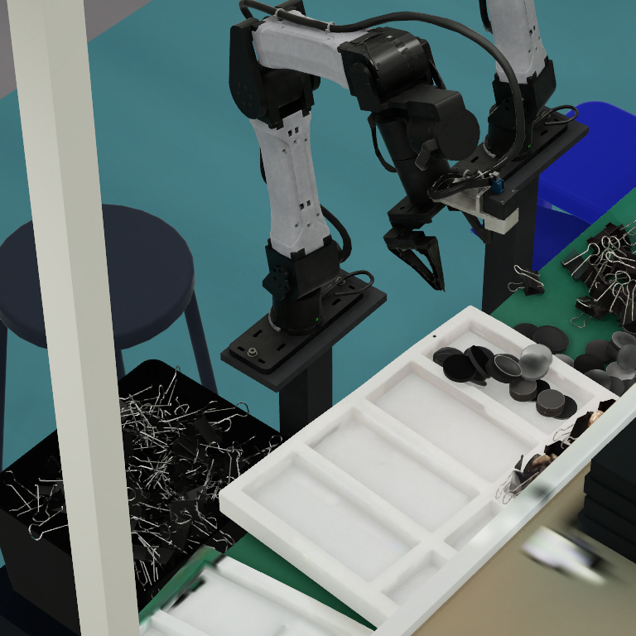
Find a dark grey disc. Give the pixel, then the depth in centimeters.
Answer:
(546, 397), 281.3 centimeters

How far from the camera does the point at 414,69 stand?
2480 millimetres

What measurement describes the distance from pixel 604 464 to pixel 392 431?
1.699ft

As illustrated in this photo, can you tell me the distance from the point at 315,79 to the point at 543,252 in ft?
3.701

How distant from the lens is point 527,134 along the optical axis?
3153mm

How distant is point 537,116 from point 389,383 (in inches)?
23.16

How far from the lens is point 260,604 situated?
259.7 cm

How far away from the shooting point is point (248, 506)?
2.681 metres

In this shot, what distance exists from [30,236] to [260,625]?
1.173 metres

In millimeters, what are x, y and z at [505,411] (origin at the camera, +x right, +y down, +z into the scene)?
(230, 115, 2790)

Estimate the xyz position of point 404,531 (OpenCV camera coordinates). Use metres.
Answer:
(0.101, 0.249, 2.657)

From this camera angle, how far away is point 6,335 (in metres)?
3.588

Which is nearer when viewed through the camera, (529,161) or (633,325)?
(633,325)

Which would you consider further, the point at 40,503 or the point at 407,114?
the point at 40,503

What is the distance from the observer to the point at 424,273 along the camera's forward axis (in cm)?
255.7

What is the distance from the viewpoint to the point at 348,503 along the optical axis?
271.5 cm

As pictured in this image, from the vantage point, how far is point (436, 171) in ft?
8.249

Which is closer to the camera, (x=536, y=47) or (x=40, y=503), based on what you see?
(x=40, y=503)
